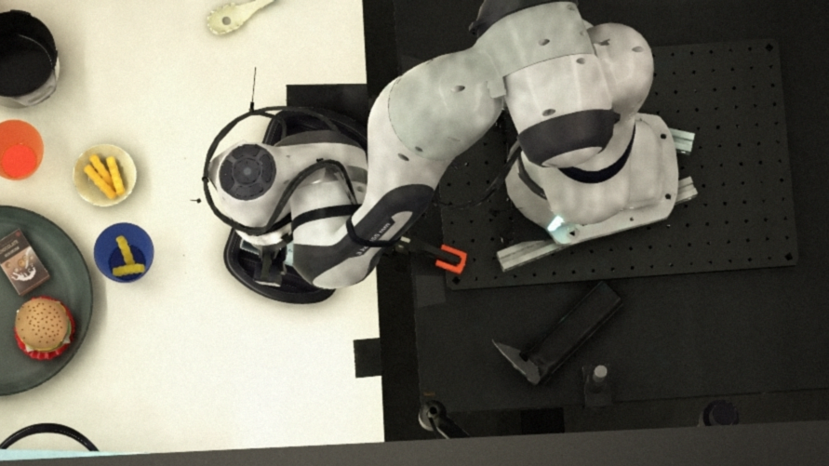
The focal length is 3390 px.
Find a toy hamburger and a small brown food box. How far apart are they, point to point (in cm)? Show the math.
Toy hamburger: pixel (46, 334), depth ≈ 433.7 cm
Small brown food box: pixel (9, 253), depth ≈ 440.3 cm
Difference across the image ≈ 11.7 cm
Depth difference = 440.3 − 433.7 = 6.6 cm
Straight-line distance = √(difference across the image² + depth difference²) = √(11.7² + 6.6²) = 13.4 cm
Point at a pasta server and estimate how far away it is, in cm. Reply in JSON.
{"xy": [241, 10], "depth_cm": 448.1}
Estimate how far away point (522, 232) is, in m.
4.372
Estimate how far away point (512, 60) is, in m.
3.700
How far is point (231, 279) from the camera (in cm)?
442.6
